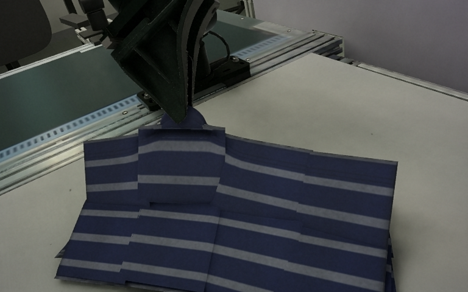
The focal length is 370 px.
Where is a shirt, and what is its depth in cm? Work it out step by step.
Pixel: (230, 202)
Edges: (86, 196), (392, 202)
Size in pixels = sqrt((392 - 86)**2 + (202 - 196)**2) = 306 px
True size ~ 29.9 cm
Depth = focal length * true size / size in pixels = 370 * 29.9 / 306 = 36.2 cm
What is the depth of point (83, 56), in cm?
95.3
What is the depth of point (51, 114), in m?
0.695
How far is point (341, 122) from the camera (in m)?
0.501
